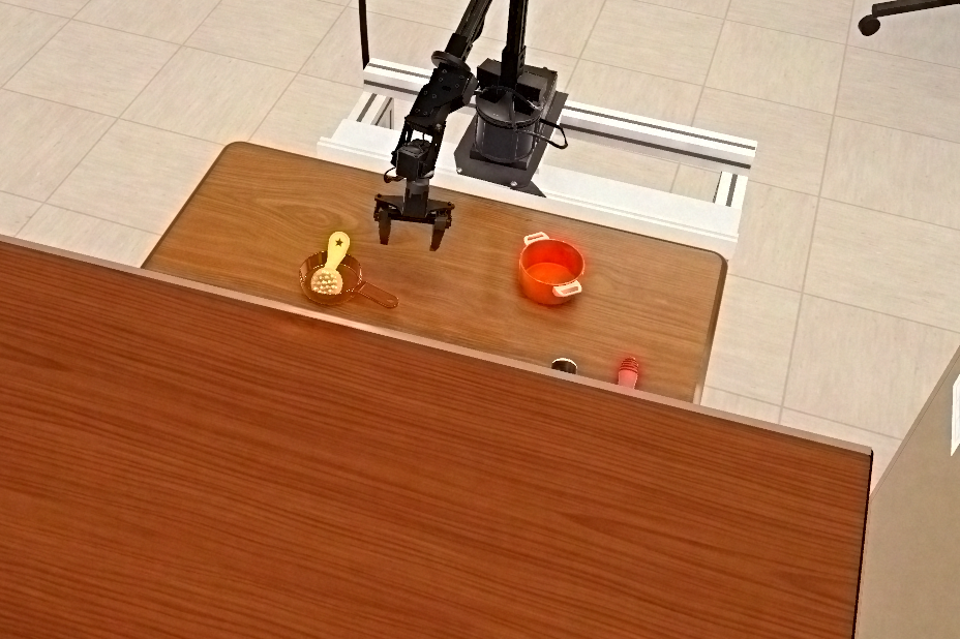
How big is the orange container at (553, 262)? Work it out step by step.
True size ≈ 8.4 cm
Opposite edges: (519, 264), (583, 273)
Apparent size = √((583 - 519)² + (273 - 264)²) = 65 px
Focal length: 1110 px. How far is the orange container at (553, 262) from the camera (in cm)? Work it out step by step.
Distance from the camera = focal length · true size / apparent size = 1110 · 8.4 / 65 = 143.4 cm
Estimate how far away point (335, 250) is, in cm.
148.1
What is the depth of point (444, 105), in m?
1.316
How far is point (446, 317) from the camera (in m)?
1.443
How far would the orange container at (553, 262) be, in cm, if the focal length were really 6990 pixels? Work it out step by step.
Distance from the camera = focal length · true size / apparent size = 6990 · 8.4 / 65 = 903.3 cm
